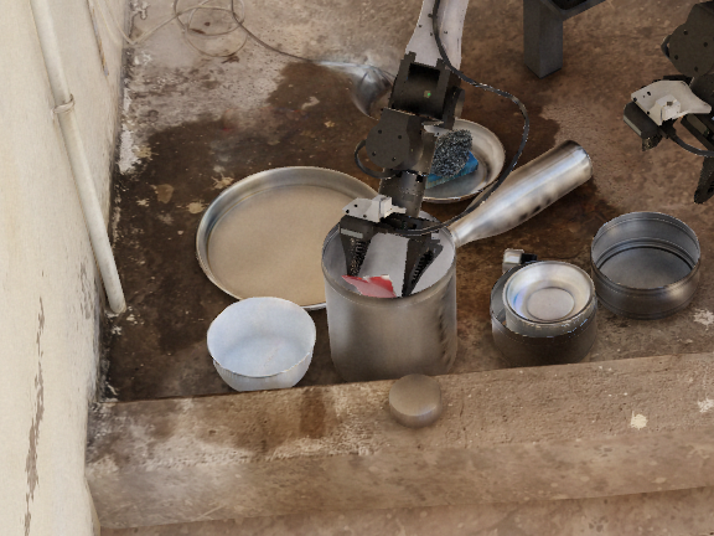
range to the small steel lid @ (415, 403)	2.45 metres
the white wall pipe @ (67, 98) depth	2.44 metres
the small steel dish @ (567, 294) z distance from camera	2.62 metres
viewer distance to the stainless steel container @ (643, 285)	2.70 metres
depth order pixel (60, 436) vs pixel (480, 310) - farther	Pixel (480, 310)
